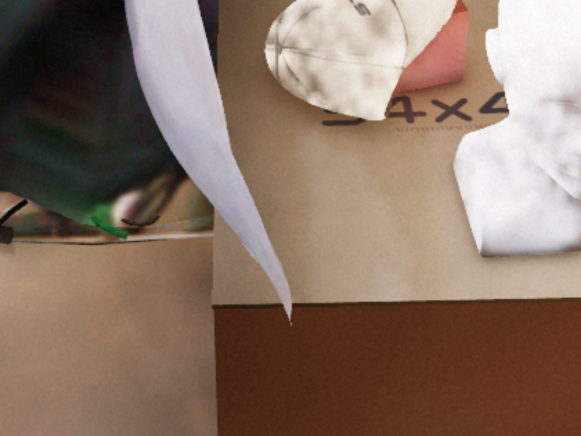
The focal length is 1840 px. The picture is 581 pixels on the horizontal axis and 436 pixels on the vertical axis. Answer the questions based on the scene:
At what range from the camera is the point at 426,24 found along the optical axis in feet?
6.624

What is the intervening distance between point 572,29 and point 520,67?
0.079 metres

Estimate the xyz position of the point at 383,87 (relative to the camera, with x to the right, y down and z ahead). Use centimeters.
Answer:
(10.2, -14.2, 201.6)

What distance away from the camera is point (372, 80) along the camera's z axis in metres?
2.012

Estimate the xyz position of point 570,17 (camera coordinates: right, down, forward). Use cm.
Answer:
(26.0, -18.6, 169.9)

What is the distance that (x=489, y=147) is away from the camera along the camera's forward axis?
1.893 metres

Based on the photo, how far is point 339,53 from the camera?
200.2cm

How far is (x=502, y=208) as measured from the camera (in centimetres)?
187.4

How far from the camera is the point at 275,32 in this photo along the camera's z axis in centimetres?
204.1

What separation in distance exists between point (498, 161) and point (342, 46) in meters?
0.236

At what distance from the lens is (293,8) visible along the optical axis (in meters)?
2.033

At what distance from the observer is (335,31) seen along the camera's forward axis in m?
2.004

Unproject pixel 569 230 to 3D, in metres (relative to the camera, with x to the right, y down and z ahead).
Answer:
(0.286, 0.013, 1.884)

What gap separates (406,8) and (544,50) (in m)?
0.339

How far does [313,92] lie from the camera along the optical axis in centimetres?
202.3
